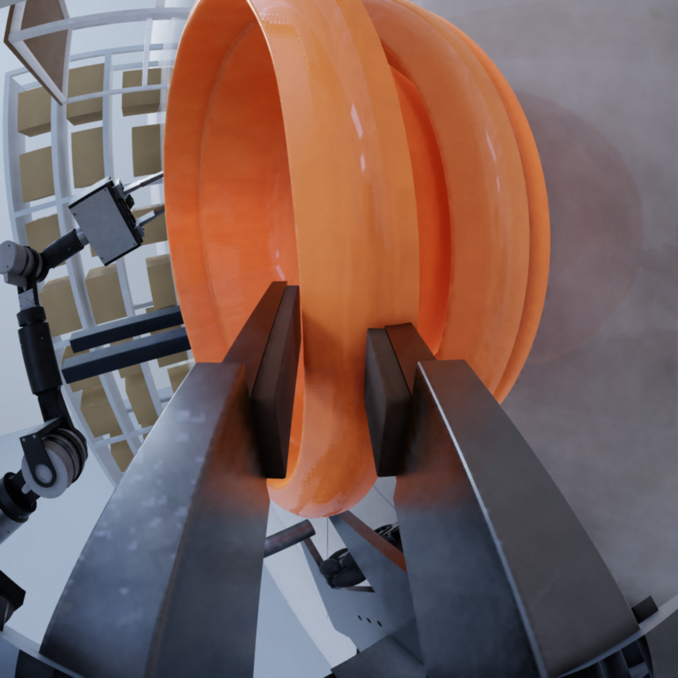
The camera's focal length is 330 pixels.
1. Depth estimate for pixel (652,446), please. (in inches)
5.4 inches
2. Estimate the extra distance from the camera to pixel (44,255) compared with pixel (326,88). (in inches)
14.7 inches
3. If I'm looking through this camera, how far away is pixel (409,535)? (in inches)
1.5 inches
4. How far back from the lens is pixel (186,312)? (in inches)
11.2 inches
5. What's the distance to pixel (172,342) from the camera position? (in inches)
35.6 inches
